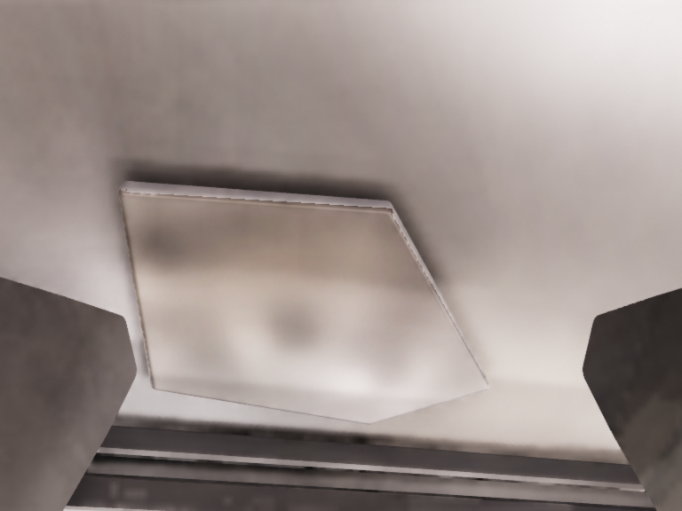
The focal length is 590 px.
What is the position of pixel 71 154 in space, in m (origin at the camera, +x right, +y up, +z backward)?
(-0.044, 0.016, -0.098)

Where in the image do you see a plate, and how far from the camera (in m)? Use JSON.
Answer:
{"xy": [316, 296], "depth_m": 0.110}

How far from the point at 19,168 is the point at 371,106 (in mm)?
58

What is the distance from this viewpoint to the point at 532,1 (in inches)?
3.53

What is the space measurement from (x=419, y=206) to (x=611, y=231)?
0.126 ft

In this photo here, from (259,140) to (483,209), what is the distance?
0.042 metres

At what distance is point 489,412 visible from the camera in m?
0.136

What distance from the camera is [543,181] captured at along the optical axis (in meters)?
0.106

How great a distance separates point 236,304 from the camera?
110 mm

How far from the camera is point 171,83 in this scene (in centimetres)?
9.3

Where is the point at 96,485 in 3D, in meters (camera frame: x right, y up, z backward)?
(-0.045, -0.043, -0.112)

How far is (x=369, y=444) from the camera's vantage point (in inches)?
5.23

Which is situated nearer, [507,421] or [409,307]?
[409,307]

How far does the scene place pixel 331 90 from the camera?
95 millimetres

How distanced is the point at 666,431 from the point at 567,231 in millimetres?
48

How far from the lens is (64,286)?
111 mm

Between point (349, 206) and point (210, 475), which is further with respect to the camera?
point (210, 475)

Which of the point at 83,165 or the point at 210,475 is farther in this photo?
the point at 210,475
